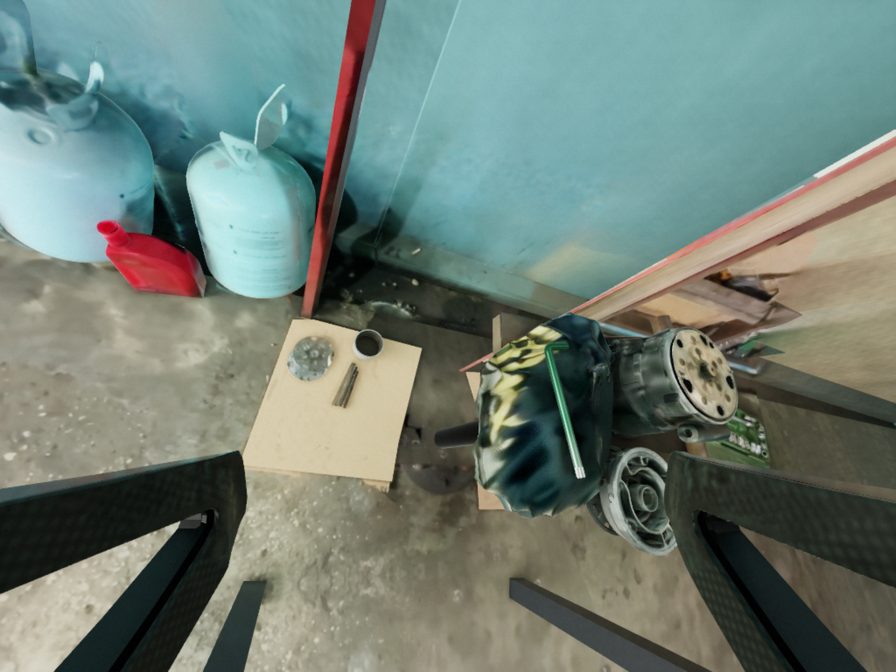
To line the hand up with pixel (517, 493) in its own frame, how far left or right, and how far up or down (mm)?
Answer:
Right by 68 mm, then down by 164 mm.
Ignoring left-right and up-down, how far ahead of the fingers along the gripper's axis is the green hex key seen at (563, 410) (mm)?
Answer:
About 245 mm.
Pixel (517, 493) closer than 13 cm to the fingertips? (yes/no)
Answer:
No.
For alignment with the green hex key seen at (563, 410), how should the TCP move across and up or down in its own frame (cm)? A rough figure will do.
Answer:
Right by 11 cm, then down by 8 cm.
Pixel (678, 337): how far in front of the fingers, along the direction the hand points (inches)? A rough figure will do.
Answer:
About 11 in.
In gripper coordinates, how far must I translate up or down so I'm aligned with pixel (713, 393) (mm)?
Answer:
Down by 74 mm.
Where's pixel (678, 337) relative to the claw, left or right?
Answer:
Right.
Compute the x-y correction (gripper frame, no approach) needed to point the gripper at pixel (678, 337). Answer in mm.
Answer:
Right by 249 mm, then down by 18 mm.
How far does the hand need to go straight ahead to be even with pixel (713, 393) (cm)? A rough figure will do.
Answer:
About 27 cm.
